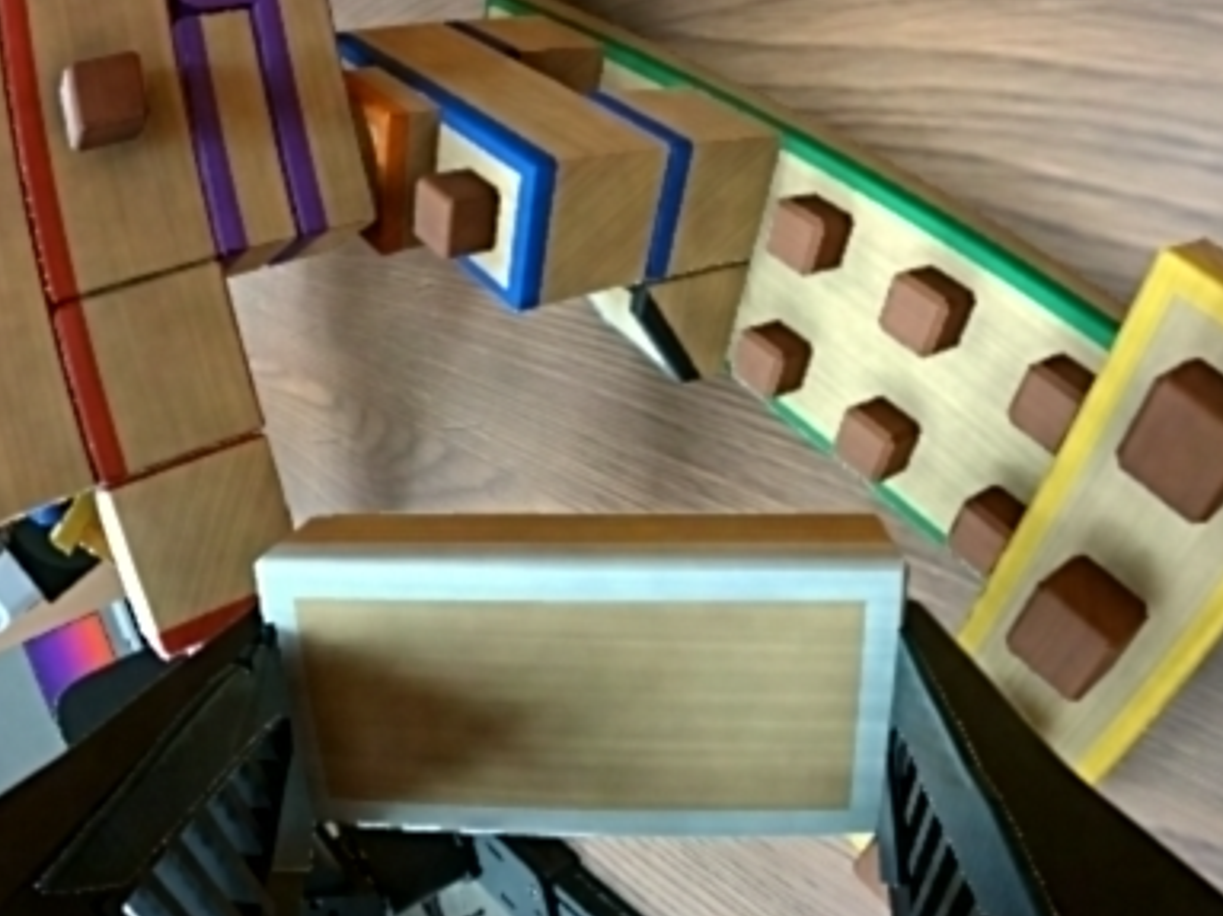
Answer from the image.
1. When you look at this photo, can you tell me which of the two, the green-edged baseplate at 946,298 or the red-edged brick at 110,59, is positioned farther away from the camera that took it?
The green-edged baseplate
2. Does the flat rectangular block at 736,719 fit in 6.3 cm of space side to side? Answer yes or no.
Yes
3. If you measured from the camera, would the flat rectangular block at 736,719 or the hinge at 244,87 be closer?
The flat rectangular block
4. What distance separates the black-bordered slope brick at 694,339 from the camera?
21.7 cm
